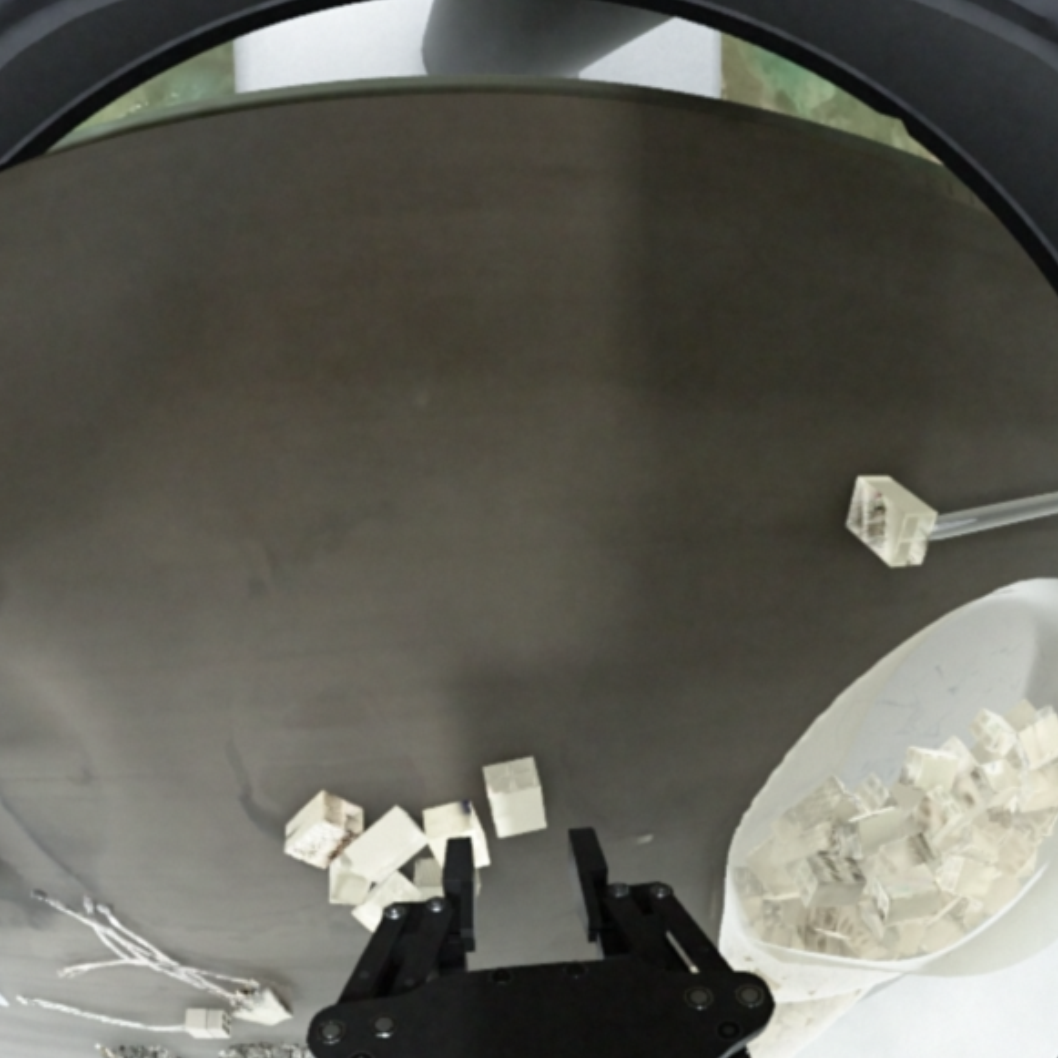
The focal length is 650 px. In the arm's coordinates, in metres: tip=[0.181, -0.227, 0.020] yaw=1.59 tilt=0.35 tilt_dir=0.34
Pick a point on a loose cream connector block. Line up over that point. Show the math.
Loose cream connector block: pixel (507, 798)
Where the gripper would land: (495, 738)
Gap right in the image ≈ 0.002 m
Gap up in the image ≈ -0.014 m
Image right, in the arm's axes = (cos(yaw), sin(yaw)) = (cos(1.59), sin(1.59)) = (-0.019, 1.000)
Image up, in the arm's axes = (-sin(yaw), cos(yaw)) = (-1.000, -0.019)
Move = gap right * image right + gap up * image up = 0.002 * (-0.019, 1.000) + (-0.014) * (-1.000, -0.019) = (0.014, 0.002) m
New position = tip + move = (0.181, -0.227) + (0.014, 0.002) = (0.195, -0.225) m
Distance to move = sqrt(0.014^2 + 0.002^2) = 0.014 m
Lined up to begin with (within 0.02 m)? 0.014 < 0.02, so yes
